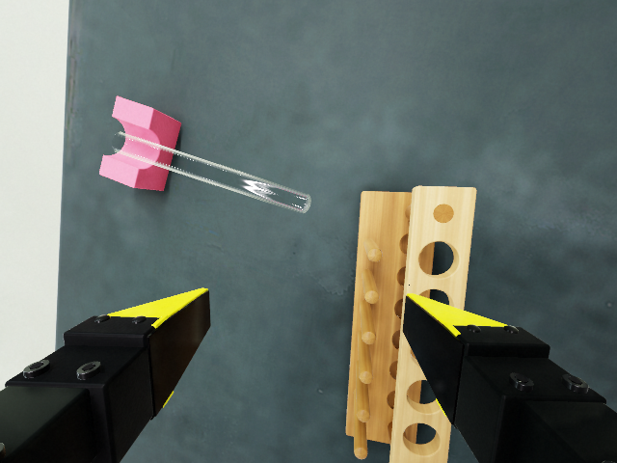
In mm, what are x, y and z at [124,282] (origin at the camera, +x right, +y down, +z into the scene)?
(-221, 61, 295)

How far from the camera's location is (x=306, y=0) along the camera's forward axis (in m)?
0.232

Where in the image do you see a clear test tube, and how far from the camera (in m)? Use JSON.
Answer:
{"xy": [169, 155], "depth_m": 0.233}

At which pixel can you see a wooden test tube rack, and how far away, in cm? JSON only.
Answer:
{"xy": [414, 217], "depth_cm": 15.1}

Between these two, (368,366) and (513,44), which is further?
(513,44)

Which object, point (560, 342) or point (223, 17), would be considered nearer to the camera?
point (560, 342)

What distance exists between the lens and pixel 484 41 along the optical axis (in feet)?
0.687

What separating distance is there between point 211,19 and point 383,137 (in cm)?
21.2

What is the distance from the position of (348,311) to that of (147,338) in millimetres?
207

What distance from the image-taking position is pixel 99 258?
0.981 ft

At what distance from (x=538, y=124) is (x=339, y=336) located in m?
0.259

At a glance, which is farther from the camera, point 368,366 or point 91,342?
point 368,366

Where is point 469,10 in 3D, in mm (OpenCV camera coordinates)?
(137, -189, 209)

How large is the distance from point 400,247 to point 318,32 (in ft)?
0.710

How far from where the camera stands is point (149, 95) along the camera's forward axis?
0.269 metres

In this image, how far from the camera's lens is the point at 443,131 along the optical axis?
22.1cm

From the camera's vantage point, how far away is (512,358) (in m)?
0.066

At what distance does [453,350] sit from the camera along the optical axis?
7.1cm

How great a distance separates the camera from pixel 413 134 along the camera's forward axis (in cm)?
22.5
